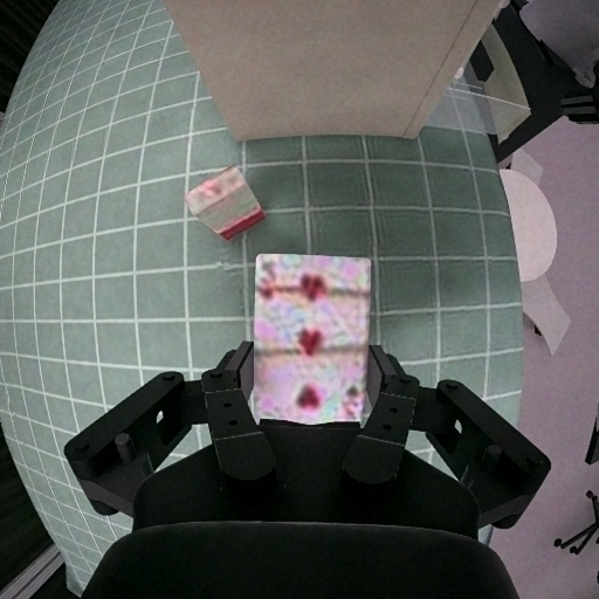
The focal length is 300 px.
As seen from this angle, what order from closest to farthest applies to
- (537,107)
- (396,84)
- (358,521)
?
1. (358,521)
2. (396,84)
3. (537,107)

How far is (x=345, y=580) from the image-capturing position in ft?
0.059

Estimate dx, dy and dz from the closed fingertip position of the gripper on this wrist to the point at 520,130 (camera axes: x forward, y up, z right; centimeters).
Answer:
(23.4, 35.4, 41.3)

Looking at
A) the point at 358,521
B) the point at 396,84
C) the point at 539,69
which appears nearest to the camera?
the point at 358,521

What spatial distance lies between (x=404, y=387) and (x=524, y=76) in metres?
0.473

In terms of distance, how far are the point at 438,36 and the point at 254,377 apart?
0.661 feet

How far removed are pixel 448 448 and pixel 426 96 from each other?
197 millimetres

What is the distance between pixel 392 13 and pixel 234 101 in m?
0.111

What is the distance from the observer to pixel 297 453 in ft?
0.230

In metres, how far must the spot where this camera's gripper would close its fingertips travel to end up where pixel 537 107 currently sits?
0.547

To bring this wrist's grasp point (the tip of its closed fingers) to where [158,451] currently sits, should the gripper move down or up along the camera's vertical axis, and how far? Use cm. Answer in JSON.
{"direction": "down", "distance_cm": 2.0}

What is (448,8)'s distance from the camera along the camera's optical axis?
0.244ft

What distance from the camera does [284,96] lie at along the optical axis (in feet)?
0.515

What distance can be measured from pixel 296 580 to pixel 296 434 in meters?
0.062

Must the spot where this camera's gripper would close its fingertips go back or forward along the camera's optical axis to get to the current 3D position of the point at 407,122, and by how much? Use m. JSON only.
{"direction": "forward", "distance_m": 0.031}

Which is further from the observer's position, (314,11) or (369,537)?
(314,11)

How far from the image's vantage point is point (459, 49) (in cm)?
9.9

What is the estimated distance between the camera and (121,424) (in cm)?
7.3

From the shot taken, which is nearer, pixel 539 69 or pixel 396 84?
pixel 396 84

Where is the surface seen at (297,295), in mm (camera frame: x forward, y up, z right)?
(145, 2, -1)

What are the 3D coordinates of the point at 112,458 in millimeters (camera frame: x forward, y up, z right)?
(64, -45, -53)

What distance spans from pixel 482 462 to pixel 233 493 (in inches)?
2.66

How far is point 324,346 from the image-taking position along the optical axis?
0.475 feet

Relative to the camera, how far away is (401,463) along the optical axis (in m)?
0.065

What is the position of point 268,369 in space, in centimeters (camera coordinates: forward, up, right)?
(14.6, -3.5, -1.6)

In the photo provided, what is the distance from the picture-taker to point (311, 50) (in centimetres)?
11.6

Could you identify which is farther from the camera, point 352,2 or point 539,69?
point 539,69
